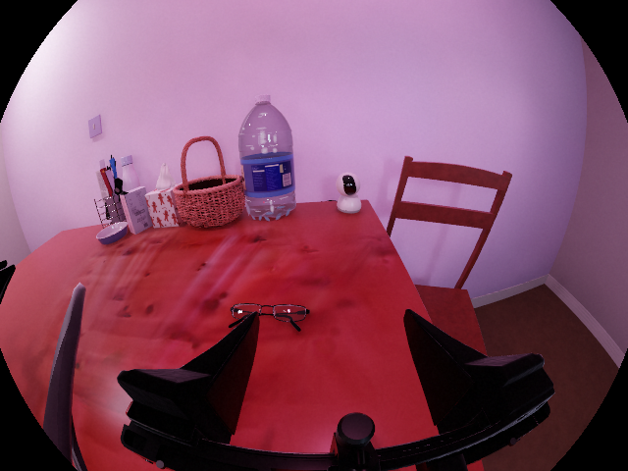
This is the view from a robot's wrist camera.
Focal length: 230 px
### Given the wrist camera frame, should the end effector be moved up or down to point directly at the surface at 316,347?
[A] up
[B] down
B

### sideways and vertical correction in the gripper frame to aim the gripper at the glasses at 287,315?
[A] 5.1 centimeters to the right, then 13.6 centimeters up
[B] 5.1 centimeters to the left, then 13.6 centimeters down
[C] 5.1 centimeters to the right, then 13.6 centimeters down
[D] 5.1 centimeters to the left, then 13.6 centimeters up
B

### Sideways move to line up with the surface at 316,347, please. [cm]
0.8 centimeters to the left

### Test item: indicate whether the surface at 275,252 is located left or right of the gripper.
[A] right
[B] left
B

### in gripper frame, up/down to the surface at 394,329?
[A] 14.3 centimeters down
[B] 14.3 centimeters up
A

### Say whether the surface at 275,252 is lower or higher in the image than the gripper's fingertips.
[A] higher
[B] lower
A

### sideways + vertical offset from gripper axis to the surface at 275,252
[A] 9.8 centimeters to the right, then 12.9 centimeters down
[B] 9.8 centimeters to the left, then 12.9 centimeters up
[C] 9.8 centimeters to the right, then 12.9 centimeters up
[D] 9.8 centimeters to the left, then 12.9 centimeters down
D

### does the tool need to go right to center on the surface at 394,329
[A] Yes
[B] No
A

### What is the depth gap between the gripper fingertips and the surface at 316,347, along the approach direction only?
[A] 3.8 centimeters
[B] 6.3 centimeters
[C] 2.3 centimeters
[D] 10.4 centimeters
D

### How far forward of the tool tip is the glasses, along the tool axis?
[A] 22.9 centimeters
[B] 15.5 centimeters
B

